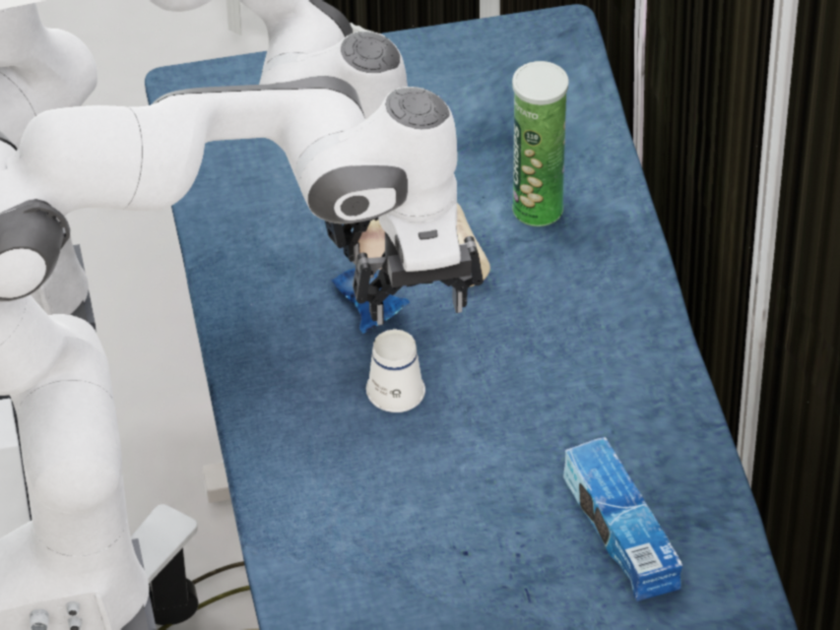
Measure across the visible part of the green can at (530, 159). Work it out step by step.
True span ~ 6.6 cm
Endpoints: (513, 159), (564, 160)
Span in pixels = sqrt((564 - 513)**2 + (160 - 159)**2) = 51 px
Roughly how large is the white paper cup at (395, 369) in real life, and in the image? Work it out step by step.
True span ~ 10.5 cm
Endpoints: (395, 330), (395, 412)
Span in pixels = 412 - 330 = 82 px
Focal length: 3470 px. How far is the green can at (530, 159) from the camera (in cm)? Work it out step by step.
Distance from the camera = focal length * true span / span in pixels = 3470 * 6.6 / 51 = 449.1 cm
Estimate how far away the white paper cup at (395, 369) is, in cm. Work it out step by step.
Distance from the camera = focal length * true span / span in pixels = 3470 * 10.5 / 82 = 444.3 cm
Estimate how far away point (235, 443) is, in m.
4.316
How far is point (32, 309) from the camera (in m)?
3.767
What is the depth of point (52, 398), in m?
3.857
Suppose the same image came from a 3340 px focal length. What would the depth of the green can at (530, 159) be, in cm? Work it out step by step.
Distance from the camera = focal length * true span / span in pixels = 3340 * 6.6 / 51 = 432.2 cm
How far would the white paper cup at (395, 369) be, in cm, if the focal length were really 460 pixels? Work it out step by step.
Distance from the camera = focal length * true span / span in pixels = 460 * 10.5 / 82 = 58.9 cm
